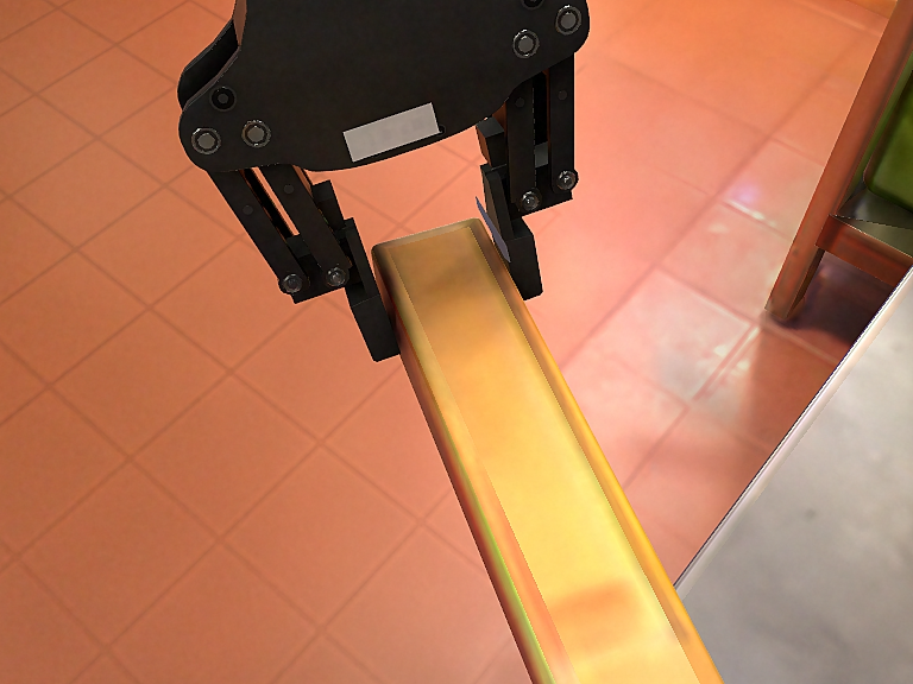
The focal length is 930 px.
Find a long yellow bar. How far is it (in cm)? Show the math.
Position in the image: (559, 506)
Opposite edges: (462, 509), (596, 439)
Apparent size = √((596 - 462)² + (509 - 439)²) = 151 px
Physical size ≈ 3.3 cm
Depth = focal length · physical size / apparent size = 930 · 3.3 / 151 = 20.3 cm
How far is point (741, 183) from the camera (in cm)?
125.4
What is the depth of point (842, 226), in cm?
96.8
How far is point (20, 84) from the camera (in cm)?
139.2
